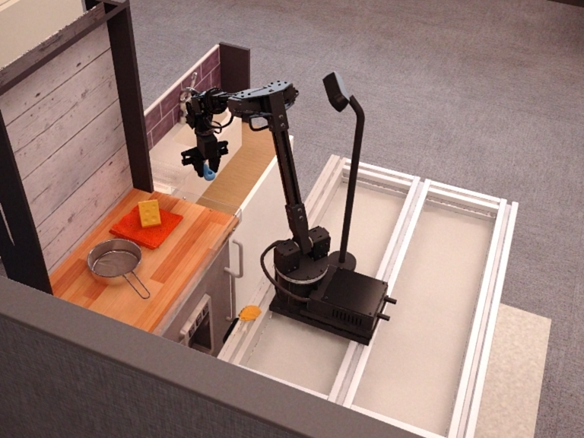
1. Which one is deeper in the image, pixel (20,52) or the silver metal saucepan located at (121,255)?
Pixel (20,52).
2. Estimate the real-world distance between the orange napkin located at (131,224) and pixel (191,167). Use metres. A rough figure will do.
0.2 m.
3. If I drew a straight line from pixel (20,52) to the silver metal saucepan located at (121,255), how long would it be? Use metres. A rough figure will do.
0.8 m.
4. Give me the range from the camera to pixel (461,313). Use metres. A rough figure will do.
1.3 m.
